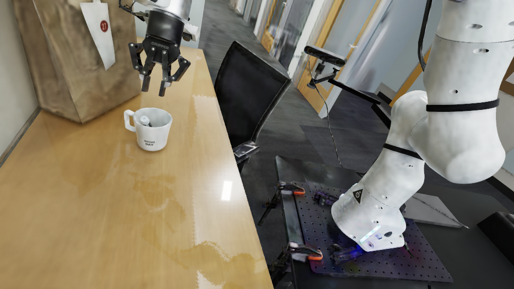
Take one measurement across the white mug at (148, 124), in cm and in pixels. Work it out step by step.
True span ≈ 11.8 cm
Endpoints: (147, 107), (151, 150)
Span in pixels = √((151 - 147)² + (150 - 107)²) = 43 px
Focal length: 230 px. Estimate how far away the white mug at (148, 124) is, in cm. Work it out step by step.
Distance from the camera = focal length · true span / span in pixels = 230 · 11.8 / 43 = 63.1 cm
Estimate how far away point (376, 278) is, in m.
0.613
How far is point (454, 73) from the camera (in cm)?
37.8
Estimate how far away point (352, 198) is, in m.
0.623
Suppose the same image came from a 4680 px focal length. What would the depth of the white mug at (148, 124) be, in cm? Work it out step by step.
Distance from the camera = focal length · true span / span in pixels = 4680 · 11.8 / 43 = 1284.3 cm
